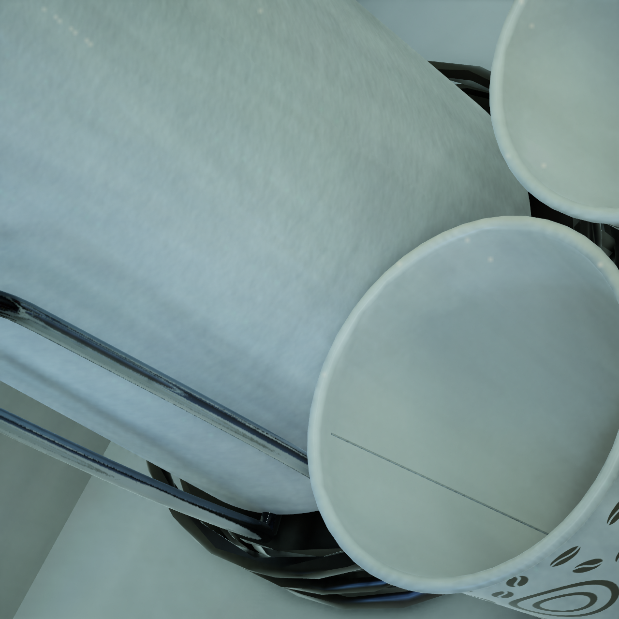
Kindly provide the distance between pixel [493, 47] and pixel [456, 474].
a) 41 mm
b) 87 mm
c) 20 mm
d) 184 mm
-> d)
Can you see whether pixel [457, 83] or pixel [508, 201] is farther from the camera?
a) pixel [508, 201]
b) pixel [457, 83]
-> b)
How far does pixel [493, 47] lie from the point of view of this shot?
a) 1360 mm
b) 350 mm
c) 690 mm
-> c)
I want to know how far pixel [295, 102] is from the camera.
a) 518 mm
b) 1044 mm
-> a)
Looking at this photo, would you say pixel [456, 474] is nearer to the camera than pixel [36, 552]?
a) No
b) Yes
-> b)
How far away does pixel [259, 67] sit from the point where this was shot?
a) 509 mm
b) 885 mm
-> a)
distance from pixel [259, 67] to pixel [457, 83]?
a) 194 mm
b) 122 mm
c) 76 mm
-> a)
